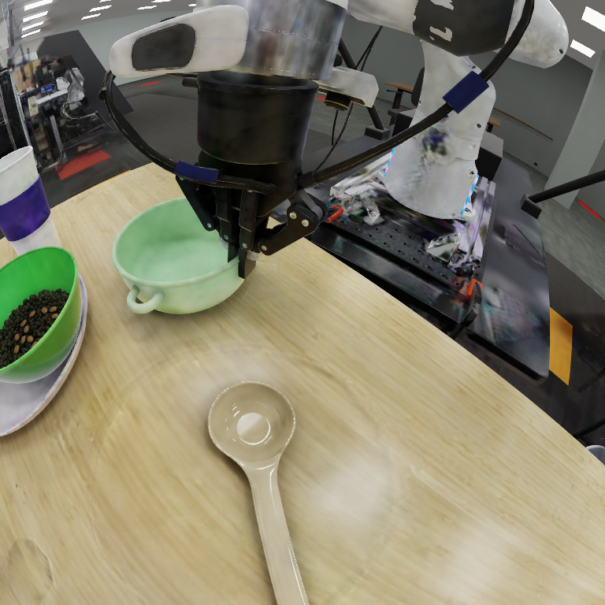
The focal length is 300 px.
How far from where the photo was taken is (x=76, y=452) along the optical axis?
177 mm

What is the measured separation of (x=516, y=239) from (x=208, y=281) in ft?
2.12

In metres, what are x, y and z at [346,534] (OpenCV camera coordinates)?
(0.032, 0.170, 0.169)

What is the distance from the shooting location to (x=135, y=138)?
0.15 m

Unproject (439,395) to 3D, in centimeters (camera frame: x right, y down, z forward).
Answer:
(13.1, 8.9, 25.3)

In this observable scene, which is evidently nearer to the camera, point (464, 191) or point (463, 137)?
point (463, 137)

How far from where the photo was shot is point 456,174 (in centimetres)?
37.3

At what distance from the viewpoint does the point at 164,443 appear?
20.0cm

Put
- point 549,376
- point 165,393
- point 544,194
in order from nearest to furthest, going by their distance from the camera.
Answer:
point 165,393, point 544,194, point 549,376

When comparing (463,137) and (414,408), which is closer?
(414,408)

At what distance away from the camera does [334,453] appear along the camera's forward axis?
0.698ft

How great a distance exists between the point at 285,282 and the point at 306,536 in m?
0.25

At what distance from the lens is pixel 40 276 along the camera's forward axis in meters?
0.25

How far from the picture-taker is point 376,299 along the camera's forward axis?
327mm

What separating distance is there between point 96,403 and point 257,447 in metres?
0.15

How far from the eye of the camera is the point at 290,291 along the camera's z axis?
1.053 feet

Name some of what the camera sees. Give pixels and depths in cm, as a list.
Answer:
- beige ladle (250, 428): 21.6 cm

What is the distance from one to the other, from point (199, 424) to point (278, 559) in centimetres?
12.2
